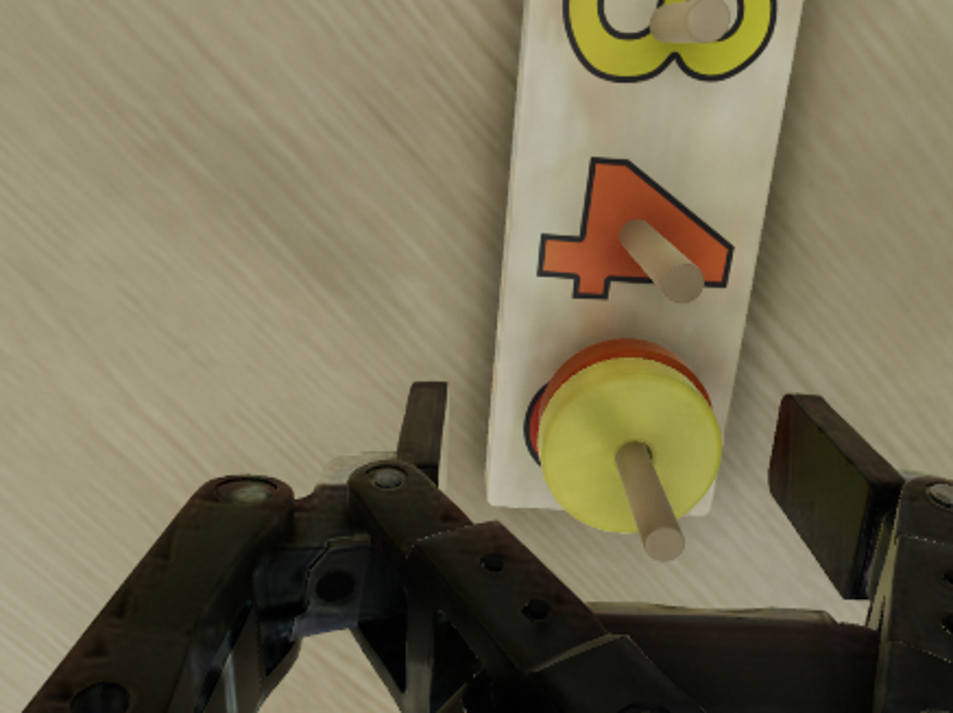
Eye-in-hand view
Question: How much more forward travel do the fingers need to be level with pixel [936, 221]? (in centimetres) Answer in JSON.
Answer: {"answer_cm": 3.1}

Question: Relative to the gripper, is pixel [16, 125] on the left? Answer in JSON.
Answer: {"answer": true}

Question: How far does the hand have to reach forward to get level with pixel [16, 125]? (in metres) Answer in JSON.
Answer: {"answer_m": 0.028}

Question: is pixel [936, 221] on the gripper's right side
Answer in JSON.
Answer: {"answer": true}

